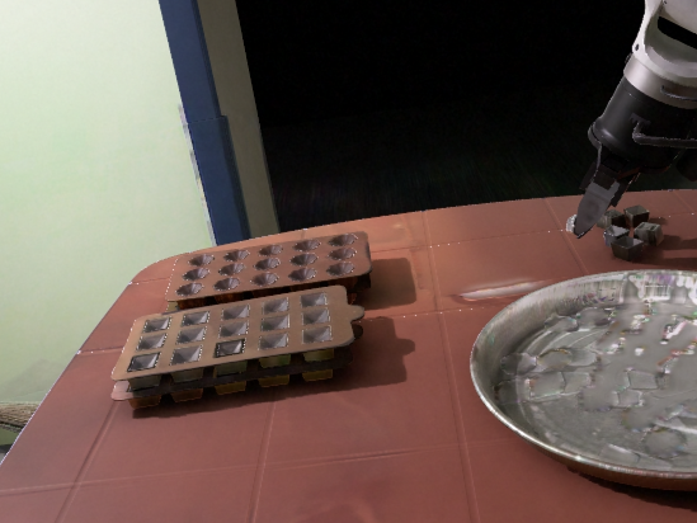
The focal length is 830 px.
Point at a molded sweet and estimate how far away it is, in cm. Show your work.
Location: (623, 251)
Endpoints: (610, 243), (641, 253)
Apparent size = √((641 - 610)² + (253 - 243)²) = 33 px
Physical size ≈ 3.2 cm
Depth = focal length · physical size / apparent size = 830 · 3.2 / 33 = 80.5 cm
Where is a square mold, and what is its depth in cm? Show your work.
Location: (183, 339)
Endpoints: (120, 355), (364, 316)
Apparent size = √((364 - 120)² + (355 - 316)²) = 247 px
Physical size ≈ 21.9 cm
Depth = focal length · physical size / apparent size = 830 · 21.9 / 247 = 73.6 cm
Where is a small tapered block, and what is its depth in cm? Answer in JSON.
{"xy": [653, 231], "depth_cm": 85.5}
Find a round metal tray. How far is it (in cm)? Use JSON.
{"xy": [662, 409], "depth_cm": 60.9}
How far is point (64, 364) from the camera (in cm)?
200.2
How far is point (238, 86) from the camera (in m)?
1.927
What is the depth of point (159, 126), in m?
1.770
